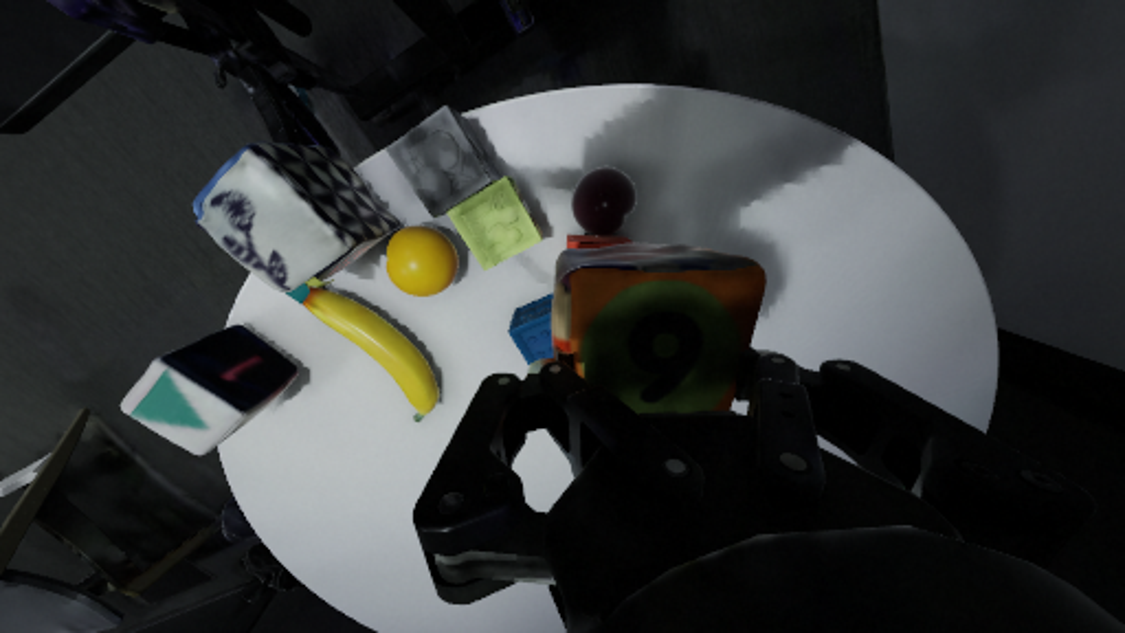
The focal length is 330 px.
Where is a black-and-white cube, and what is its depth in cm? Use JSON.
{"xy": [196, 403], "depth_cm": 28.2}
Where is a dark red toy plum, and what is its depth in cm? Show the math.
Pixel: (589, 205)
Opposite edges: (580, 224), (628, 176)
Size in the image = √((628 − 580)² + (224 − 176)²) = 68 px
True size ≈ 5.2 cm
Distance from the camera = focal length × true size / size in the image = 330 × 5.2 / 68 = 25.2 cm
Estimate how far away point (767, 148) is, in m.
0.281
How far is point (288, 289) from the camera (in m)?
0.243
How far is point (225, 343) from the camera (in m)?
0.310
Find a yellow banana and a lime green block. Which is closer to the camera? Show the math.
Yellow banana: at (409, 368), depth ≈ 32.6 cm
Lime green block: at (495, 234), depth ≈ 25.5 cm
Depths: 25.5 < 32.6
Answer: lime green block
